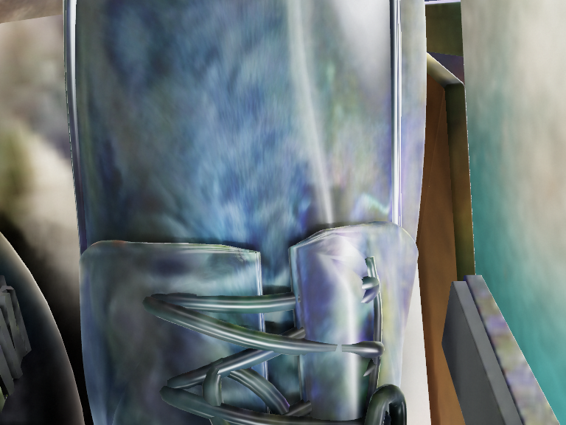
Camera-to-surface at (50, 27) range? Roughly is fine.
0.19m

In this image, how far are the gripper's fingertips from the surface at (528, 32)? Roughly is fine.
0.28m

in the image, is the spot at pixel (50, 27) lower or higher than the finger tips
higher

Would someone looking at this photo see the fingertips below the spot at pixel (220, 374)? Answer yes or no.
no

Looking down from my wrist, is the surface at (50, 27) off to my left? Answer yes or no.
yes

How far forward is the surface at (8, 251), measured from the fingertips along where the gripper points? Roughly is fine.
0.04m

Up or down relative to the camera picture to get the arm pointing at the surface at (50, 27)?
up

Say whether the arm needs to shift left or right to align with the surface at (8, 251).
left

